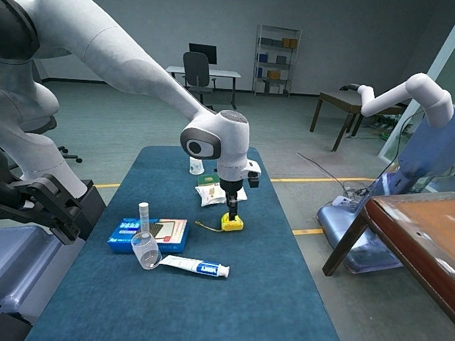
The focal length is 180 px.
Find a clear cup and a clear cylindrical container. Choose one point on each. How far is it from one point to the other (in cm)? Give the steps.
Clear cup: at (146, 254), depth: about 49.4 cm
Clear cylindrical container: at (146, 231), depth: about 48.7 cm
Offset in the image plane: about 6.3 cm
Depth offset = 49.4 - 48.7 = 0.7 cm
Total distance = sqrt(offset in the image plane^2 + depth offset^2) = sqrt(6.3^2 + 0.7^2) = 6.3 cm
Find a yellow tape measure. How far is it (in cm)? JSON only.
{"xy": [232, 223], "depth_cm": 66.4}
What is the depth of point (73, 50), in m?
0.352
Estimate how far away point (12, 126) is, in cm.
52.2
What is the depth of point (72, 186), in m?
0.698
